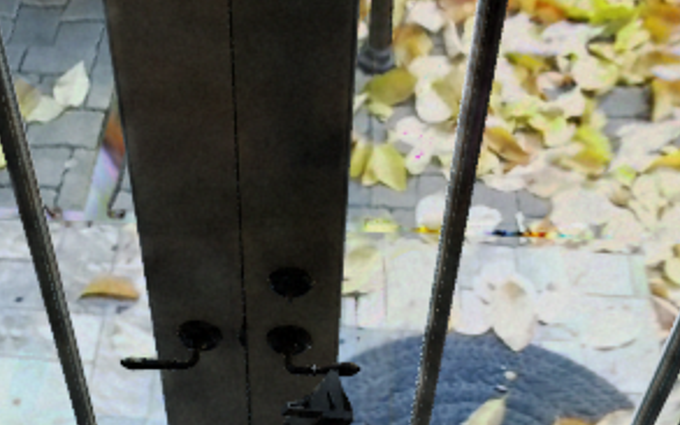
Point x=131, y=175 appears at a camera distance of 1.44 m.
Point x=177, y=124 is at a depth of 1.36 m.
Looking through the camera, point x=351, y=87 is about 1.31 m away.
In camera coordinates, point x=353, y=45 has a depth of 1.26 m.
